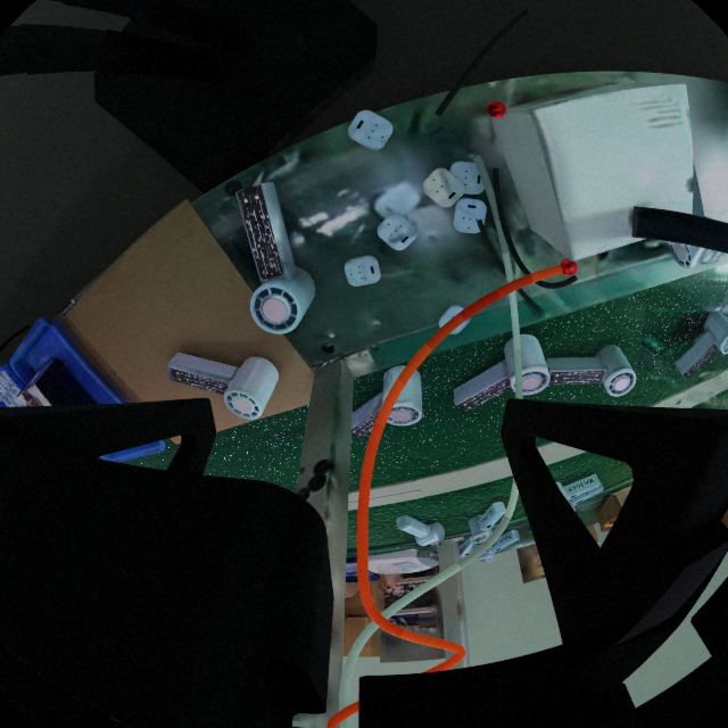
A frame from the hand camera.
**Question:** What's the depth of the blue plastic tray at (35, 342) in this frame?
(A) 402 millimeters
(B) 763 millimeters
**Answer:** (A)

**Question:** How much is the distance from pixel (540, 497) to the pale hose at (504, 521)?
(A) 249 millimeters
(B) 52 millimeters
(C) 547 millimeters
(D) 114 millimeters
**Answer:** (A)

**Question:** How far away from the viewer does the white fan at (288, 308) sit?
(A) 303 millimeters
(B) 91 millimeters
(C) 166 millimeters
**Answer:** (A)

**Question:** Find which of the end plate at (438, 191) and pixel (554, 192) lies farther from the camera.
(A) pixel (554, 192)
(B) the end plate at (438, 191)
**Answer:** (B)

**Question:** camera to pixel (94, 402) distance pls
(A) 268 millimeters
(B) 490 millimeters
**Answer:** (B)

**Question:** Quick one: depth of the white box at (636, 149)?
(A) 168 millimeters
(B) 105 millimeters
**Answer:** (A)

